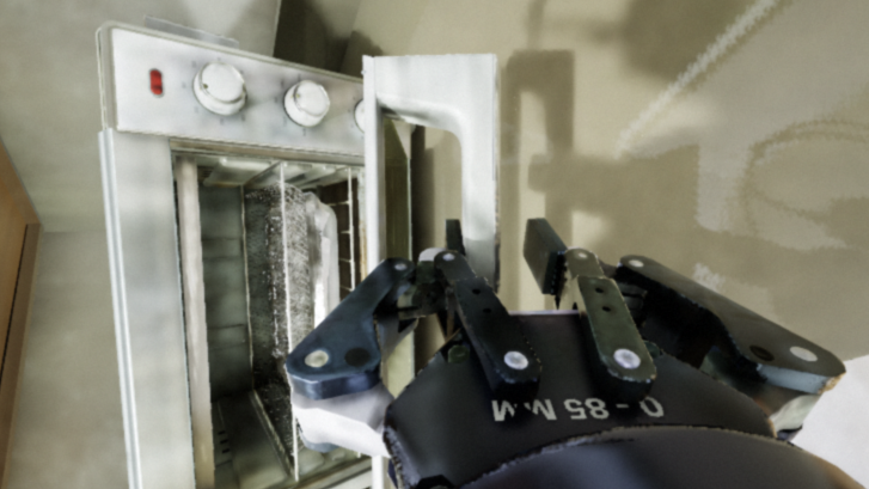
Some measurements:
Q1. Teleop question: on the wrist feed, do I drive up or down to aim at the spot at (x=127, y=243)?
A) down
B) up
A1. A

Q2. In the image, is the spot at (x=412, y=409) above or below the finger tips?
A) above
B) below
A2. B

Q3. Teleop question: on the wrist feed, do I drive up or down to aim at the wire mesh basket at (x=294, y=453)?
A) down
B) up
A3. A

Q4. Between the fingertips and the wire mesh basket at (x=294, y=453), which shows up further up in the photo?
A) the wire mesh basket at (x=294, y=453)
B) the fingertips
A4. B

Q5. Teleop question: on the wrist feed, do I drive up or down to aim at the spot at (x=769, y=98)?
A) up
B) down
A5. A

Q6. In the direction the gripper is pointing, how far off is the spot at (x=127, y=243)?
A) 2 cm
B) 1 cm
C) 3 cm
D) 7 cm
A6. D

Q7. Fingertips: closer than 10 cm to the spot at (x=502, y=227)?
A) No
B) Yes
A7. A

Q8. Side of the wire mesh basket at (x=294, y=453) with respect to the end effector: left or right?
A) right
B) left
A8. B

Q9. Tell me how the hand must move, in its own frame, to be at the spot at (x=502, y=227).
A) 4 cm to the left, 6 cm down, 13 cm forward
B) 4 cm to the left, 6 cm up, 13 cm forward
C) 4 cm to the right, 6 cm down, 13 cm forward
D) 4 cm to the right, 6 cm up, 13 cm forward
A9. C

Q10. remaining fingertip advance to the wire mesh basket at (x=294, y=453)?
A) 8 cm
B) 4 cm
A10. B

